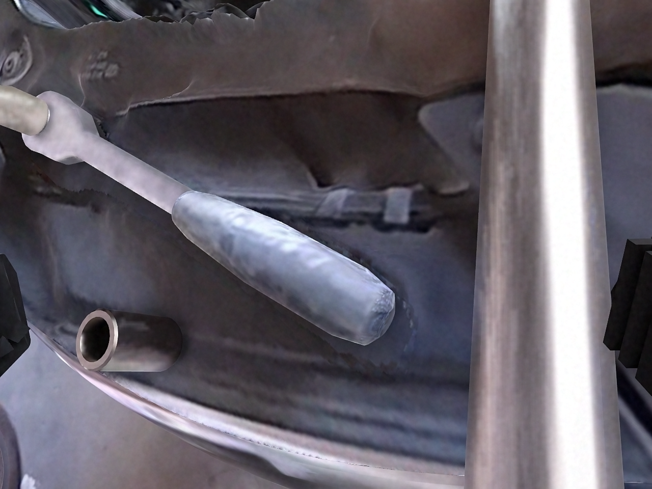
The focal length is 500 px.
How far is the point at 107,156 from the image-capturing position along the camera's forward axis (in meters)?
0.253

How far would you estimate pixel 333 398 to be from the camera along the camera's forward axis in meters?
0.202

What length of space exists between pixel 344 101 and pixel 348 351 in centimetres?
10.6

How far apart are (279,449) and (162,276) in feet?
0.323

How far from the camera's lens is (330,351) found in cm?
20.5

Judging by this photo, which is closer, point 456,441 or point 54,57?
point 456,441

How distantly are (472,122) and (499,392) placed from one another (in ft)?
0.367

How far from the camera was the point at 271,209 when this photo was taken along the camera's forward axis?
0.741 ft

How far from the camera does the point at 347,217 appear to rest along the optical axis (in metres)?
0.211

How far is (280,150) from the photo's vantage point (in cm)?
24.0

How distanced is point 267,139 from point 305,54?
1.71 inches

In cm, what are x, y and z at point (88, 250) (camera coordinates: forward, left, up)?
(27.3, 13.1, -0.4)

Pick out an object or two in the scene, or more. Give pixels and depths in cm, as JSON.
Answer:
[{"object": "ratchet", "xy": [257, 247], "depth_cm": 18.8}, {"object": "small socket", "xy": [20, 105], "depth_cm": 26.7}, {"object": "metal socket", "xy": [101, 342], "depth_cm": 21.5}]

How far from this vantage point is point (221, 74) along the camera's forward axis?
254mm

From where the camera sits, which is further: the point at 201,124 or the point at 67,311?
the point at 67,311

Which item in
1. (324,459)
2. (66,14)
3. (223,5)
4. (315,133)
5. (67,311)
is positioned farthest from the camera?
(66,14)

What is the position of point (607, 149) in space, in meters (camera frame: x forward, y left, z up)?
(0.168, -0.096, 0.032)

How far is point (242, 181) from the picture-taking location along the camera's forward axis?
0.800 feet
